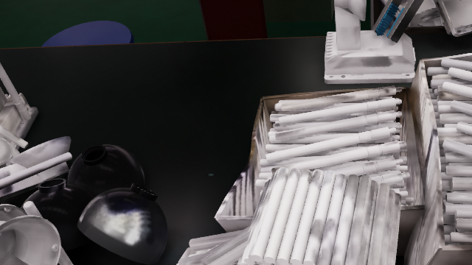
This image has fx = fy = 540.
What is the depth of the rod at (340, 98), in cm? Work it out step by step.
Real size ≈ 15.2 cm
Opposite edges: (281, 107), (401, 89)
Size in pixels = sqrt((401 - 281)^2 + (107 - 89)^2) = 121 px
Distance from the camera = focal length * real size / size in pixels = 540 * 15.2 / 121 = 67.8 cm
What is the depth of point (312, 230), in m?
0.448
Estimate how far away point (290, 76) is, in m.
0.845
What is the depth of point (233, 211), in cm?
58.5
